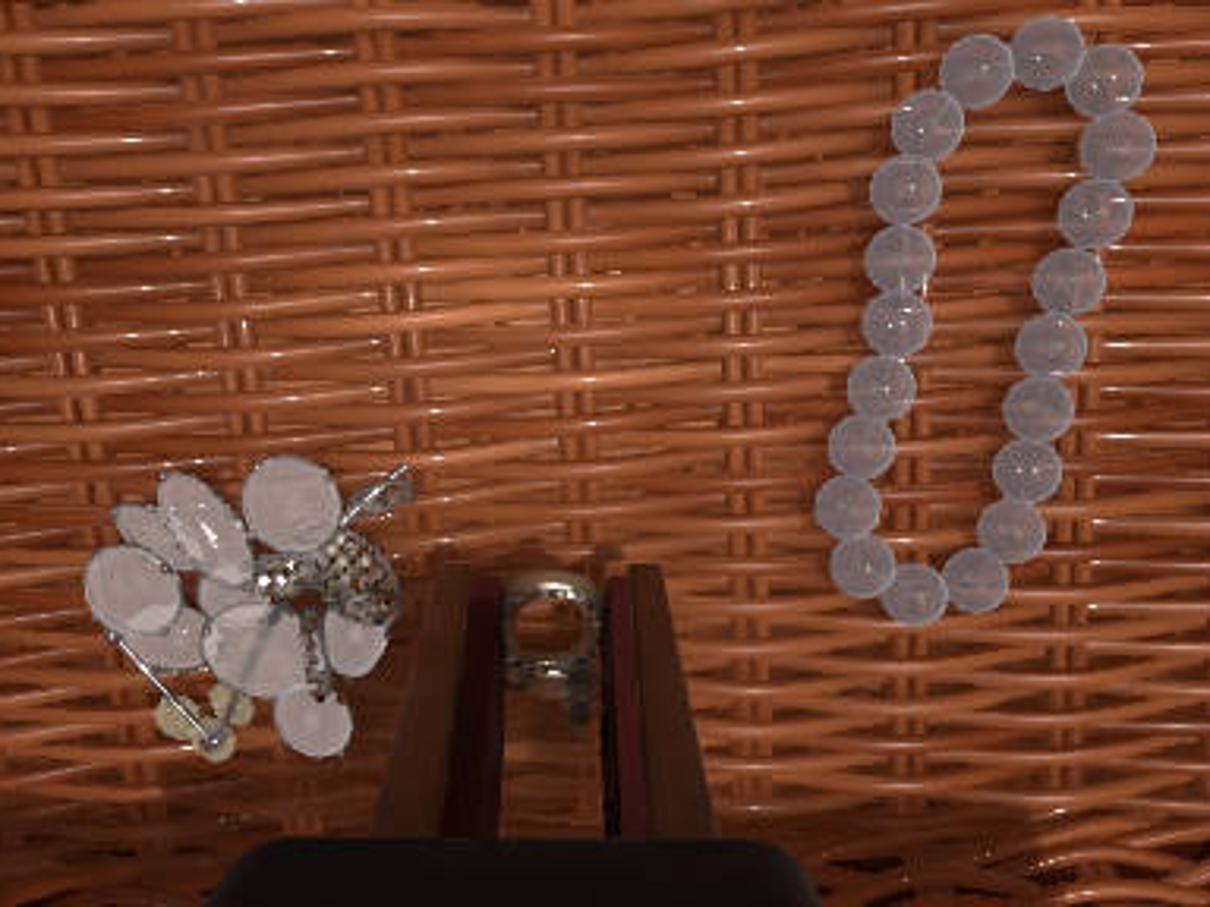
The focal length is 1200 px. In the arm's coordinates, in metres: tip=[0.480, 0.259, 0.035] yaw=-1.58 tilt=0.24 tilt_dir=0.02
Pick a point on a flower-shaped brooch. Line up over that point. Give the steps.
Flower-shaped brooch: at (285, 637)
Spot straight below the gripper: (554, 572)
Gap right in the picture ~ -0.032 m
Gap up in the picture ~ -0.004 m
Picture right, in the arm's axes = (cos(yaw), sin(yaw)) = (cos(-1.58), sin(-1.58)) = (-0.009, -1.000)
Picture up, in the arm's axes = (-sin(yaw), cos(yaw)) = (1.000, -0.009)
Move = gap right * picture right + gap up * picture up = -0.032 * (-0.009, -1.000) + (-0.004) * (1.000, -0.009) = (-0.004, 0.032) m
New position = tip + move = (0.480, 0.259) + (-0.004, 0.032) = (0.476, 0.291) m
Length of the move = sqrt((-0.004)**2 + 0.032**2) = 0.032 m
Lined up to begin with (within 0.02 m)? 0.032 >= 0.02, so no
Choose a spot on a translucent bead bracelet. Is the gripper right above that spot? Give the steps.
Translucent bead bracelet: at (1085, 80)
Spot straight below the gripper: (554, 572)
Gap right in the picture ~ 0.058 m
Gap up in the picture ~ 0.062 m
Picture right, in the arm's axes = (cos(yaw), sin(yaw)) = (cos(-1.58), sin(-1.58)) = (-0.009, -1.000)
Picture up, in the arm's axes = (-sin(yaw), cos(yaw)) = (1.000, -0.009)
Move = gap right * picture right + gap up * picture up = 0.058 * (-0.009, -1.000) + 0.062 * (1.000, -0.009) = (0.061, -0.059) m
New position = tip + move = (0.480, 0.259) + (0.061, -0.059) = (0.541, 0.200) m
Length of the move = sqrt(0.061**2 + (-0.059)**2) = 0.085 m
Lined up (within 0.02 m)? 0.085 >= 0.02, so no
